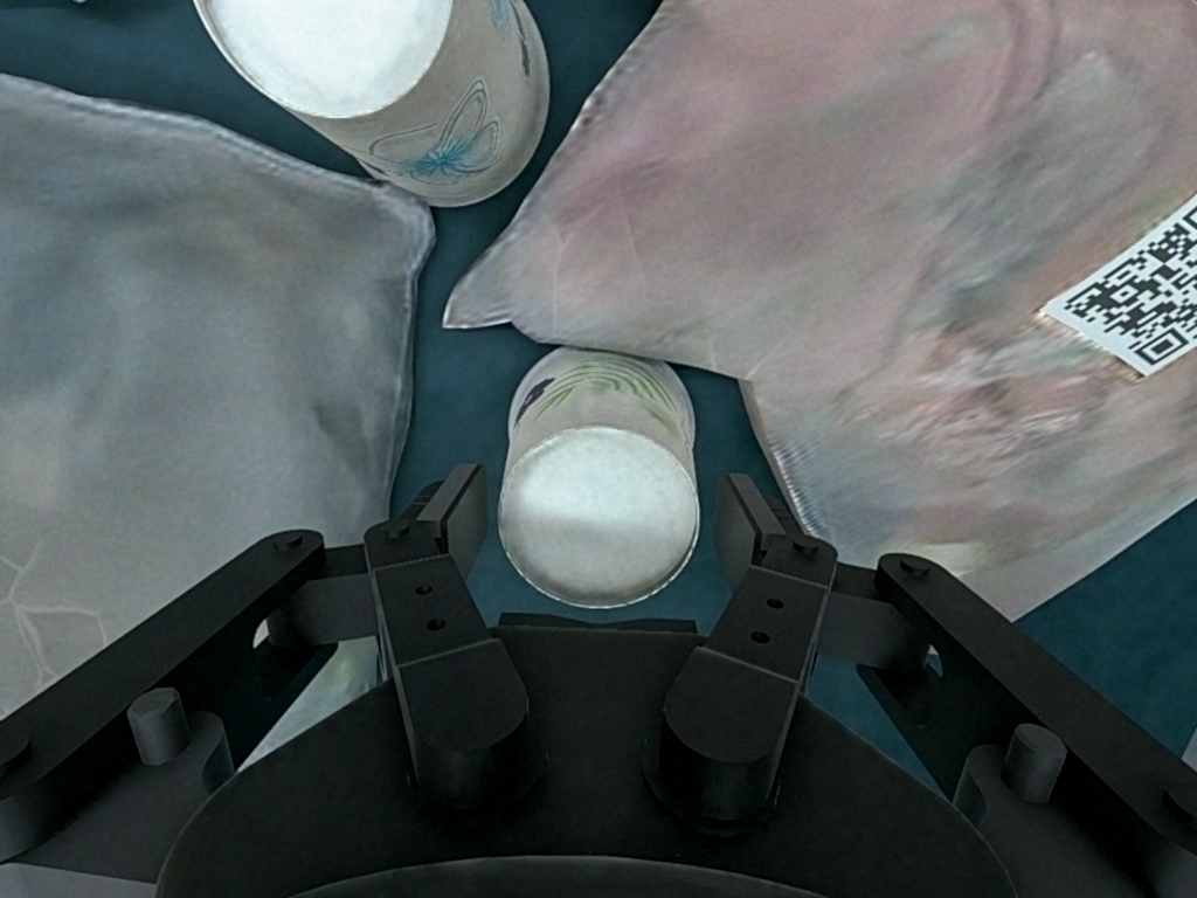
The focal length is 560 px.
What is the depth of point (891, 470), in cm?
19.3
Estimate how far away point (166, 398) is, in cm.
17.1
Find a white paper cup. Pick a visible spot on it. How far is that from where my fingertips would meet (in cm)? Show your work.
Where the fingertips would meet: at (601, 502), depth ≈ 15.4 cm
White paper cup: at (604, 434), depth ≈ 14.0 cm
Ahead = object depth - fingertip depth = 14.0 - 15.4 = -1.4 cm
Right of the fingertips ≈ 0.1 cm
Down from the fingertips ≈ -1.9 cm
Total distance = sqrt(ahead^2 + right^2 + down^2) = sqrt((-1.4)^2 + 0.1^2 + (-1.9)^2) = 2.4 cm
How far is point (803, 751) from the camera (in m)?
0.064
